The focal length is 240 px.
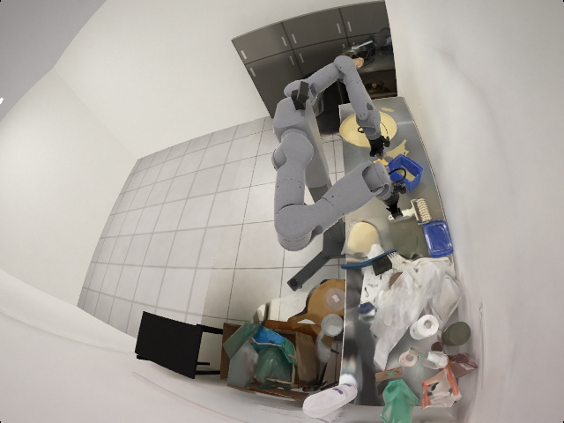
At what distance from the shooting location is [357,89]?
950 millimetres

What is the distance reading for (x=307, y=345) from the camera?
3.631ft

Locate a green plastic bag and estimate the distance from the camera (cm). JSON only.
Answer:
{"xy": [399, 410], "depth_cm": 52.7}

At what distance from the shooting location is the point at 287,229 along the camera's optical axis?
2.013 ft

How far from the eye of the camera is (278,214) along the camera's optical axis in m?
0.64

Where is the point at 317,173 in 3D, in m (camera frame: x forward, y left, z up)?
(1.061, -0.159, 0.170)

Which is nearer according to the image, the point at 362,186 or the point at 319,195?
the point at 362,186

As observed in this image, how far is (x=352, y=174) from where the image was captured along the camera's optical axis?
68.8cm

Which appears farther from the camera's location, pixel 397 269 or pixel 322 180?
pixel 322 180

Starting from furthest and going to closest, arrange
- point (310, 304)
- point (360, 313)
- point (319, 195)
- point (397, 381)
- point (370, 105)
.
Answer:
point (310, 304)
point (319, 195)
point (370, 105)
point (360, 313)
point (397, 381)

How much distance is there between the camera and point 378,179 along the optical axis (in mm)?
699

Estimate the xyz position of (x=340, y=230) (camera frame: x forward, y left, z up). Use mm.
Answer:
(1536, -380, -123)

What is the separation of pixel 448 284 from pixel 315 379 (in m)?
0.86

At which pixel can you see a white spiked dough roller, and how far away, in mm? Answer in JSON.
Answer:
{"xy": [423, 211], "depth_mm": 899}

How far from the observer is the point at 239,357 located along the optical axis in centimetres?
103.2

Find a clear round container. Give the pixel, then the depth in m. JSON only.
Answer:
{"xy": [336, 322], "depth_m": 1.225}

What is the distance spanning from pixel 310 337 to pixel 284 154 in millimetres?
969

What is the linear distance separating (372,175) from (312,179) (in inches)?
16.60

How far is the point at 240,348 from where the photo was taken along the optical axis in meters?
1.08

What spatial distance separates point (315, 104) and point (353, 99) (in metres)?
1.10
